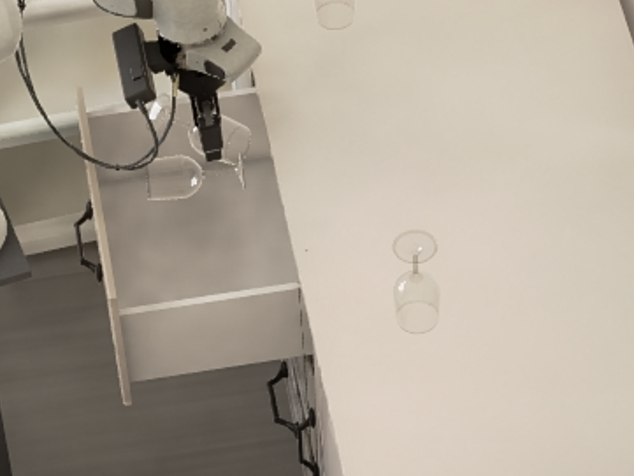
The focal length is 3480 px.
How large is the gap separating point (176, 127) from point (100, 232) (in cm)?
29.6

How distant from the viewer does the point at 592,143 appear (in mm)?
4413

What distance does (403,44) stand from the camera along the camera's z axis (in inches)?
179.02

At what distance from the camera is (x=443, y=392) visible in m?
4.148

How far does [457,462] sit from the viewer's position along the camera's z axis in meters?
4.076

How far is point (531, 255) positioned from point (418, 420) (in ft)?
0.964

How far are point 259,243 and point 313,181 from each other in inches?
8.45

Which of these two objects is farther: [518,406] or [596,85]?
[596,85]

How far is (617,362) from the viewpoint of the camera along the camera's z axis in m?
4.168

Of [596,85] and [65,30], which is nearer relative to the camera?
[596,85]

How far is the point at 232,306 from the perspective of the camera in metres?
4.358

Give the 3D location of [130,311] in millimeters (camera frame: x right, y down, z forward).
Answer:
(-232, 92, 4339)

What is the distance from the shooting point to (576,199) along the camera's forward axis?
434.9cm

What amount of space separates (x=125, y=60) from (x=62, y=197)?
3.240 ft

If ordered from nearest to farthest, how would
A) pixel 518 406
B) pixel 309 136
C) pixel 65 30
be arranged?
pixel 518 406
pixel 309 136
pixel 65 30

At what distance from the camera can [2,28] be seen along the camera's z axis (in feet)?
13.362

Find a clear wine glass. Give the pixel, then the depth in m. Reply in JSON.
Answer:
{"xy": [418, 299], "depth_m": 4.167}

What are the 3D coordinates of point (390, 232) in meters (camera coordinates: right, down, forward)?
(0.091, -0.007, 4.325)
